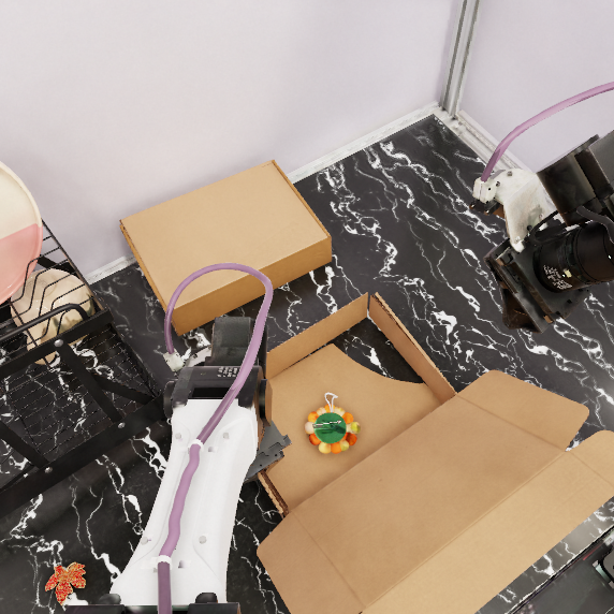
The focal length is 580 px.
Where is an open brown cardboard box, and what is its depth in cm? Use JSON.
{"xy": [352, 529], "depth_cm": 60.3}
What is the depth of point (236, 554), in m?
0.707
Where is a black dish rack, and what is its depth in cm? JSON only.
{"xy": [6, 491], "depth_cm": 66.4}
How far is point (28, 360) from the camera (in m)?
0.560
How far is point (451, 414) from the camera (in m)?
0.707
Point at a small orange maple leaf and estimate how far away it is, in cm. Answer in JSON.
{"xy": [79, 583], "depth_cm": 68.4}
